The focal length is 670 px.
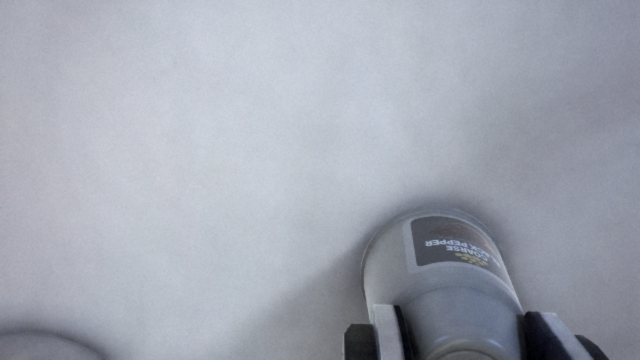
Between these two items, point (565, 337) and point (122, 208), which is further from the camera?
point (122, 208)

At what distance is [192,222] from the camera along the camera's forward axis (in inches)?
8.37

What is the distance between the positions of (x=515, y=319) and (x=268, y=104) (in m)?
0.095

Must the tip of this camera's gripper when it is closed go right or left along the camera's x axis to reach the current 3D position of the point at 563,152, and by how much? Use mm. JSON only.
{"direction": "right", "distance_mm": 41}

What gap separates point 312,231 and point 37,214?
0.286ft

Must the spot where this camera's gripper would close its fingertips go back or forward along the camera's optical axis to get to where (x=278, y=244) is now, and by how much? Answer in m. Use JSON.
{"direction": "forward", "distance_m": 0.051}

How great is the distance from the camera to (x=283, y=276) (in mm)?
216

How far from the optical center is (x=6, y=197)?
212mm

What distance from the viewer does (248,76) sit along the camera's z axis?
202mm

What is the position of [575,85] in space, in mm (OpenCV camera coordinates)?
(76, -28, 201)

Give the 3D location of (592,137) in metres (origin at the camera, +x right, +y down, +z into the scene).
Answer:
(0.083, -0.013, 0.204)

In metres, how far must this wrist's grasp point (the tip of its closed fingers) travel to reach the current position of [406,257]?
0.026

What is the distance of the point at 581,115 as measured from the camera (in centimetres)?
20.3

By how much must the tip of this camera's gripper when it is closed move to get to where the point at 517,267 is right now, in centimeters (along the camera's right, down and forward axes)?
(3.0, -1.2, 5.1)

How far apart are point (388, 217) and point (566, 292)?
0.062 meters

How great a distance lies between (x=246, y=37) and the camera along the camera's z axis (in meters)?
0.200

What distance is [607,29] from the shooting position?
19.7 centimetres

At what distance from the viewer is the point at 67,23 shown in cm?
20.0

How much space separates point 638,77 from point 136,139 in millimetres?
152

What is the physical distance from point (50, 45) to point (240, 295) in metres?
0.096

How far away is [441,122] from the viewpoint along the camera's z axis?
20.4 cm

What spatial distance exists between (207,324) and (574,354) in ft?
0.402

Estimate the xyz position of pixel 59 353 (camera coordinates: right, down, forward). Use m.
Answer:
(-0.081, 0.054, 0.209)

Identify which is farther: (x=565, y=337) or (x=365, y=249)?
(x=365, y=249)
